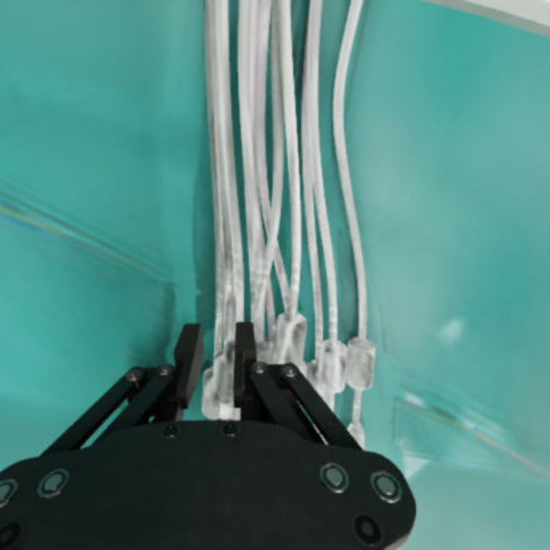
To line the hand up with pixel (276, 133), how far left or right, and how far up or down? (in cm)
right: 2.5 centimetres, up: 8.2 centimetres
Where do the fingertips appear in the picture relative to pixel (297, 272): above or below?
below
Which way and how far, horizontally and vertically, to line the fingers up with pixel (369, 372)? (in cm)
right: 9.0 centimetres, down: 5.4 centimetres
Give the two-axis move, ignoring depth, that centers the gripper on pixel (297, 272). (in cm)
right: 3.8 centimetres, up: 1.8 centimetres
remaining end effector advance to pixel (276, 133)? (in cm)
3.1 centimetres
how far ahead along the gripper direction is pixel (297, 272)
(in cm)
2.9 centimetres
